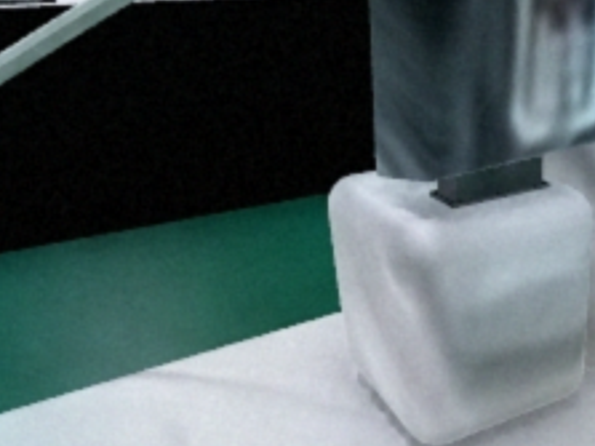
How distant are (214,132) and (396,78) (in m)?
0.19

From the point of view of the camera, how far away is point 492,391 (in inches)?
2.86

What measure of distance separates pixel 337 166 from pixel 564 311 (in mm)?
200

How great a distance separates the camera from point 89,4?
0.12 m

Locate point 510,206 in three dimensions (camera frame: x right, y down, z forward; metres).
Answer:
(0.024, -0.002, 0.068)

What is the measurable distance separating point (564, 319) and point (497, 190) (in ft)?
0.06

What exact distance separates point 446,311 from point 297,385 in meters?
0.03

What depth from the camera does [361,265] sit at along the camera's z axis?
7.8 cm

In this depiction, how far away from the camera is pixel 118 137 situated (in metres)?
0.24

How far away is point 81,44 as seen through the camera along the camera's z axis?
0.720 feet

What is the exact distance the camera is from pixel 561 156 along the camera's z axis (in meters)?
0.08

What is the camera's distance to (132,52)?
0.22 meters

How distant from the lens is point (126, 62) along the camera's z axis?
0.738 feet

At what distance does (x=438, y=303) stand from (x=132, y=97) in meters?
0.18

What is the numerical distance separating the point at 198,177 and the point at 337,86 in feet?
0.20

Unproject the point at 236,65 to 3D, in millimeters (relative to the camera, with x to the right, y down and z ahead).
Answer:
(-19, -54, 235)

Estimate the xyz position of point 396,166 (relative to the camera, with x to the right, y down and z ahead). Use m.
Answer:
(0.011, -0.006, 0.069)

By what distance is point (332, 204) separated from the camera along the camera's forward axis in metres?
0.08
